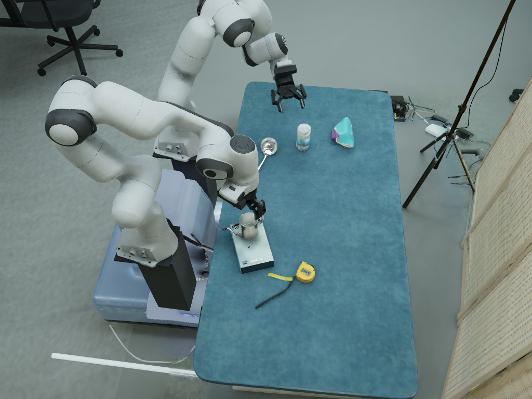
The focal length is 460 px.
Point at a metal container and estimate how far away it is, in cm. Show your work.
Position in the image: (248, 227)
Edges: (240, 234), (247, 212)
Size in pixels = √((247 − 240)² + (234 − 212)²) = 23 px
Actual size ≈ 8.7 cm
Depth = focal length × actual size / size in pixels = 460 × 8.7 / 23 = 174.0 cm
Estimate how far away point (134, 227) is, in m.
1.374
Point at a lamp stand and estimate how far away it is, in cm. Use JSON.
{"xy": [437, 160], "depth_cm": 254.7}
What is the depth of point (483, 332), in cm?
186.2
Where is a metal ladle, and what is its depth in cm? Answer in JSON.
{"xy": [265, 146], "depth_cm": 196.8}
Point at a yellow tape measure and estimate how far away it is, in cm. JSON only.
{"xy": [305, 276], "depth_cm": 158.9}
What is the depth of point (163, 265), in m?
1.642
